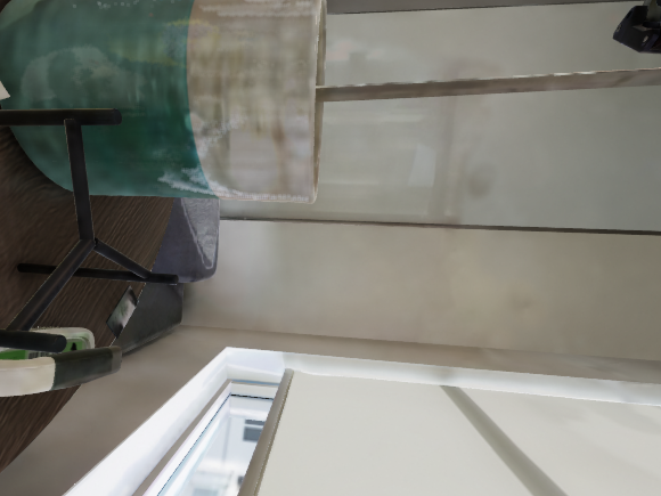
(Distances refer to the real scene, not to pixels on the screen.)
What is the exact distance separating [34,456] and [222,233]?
1251 millimetres

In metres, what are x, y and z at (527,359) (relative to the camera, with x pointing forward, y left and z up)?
(1.534, -0.804, -0.505)

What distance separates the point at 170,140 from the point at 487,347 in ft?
5.883

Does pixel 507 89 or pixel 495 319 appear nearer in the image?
pixel 507 89

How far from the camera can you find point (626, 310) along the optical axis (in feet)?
5.630

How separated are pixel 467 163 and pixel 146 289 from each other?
4.930 feet

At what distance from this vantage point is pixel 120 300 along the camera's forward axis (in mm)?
304

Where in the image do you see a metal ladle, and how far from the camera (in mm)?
(323,91), 253 mm

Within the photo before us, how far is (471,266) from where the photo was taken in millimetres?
1705

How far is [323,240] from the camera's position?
1.691m

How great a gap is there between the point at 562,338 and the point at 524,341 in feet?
0.527

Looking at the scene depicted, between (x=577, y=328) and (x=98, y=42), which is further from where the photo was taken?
(x=577, y=328)

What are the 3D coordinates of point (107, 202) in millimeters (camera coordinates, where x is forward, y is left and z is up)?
(290, 211, 39)

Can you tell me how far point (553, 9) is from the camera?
1.754 metres

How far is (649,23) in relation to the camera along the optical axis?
332mm

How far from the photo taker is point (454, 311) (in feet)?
5.563

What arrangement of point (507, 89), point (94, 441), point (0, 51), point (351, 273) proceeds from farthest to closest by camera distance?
point (351, 273) → point (94, 441) → point (507, 89) → point (0, 51)

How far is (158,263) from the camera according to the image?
1248 mm
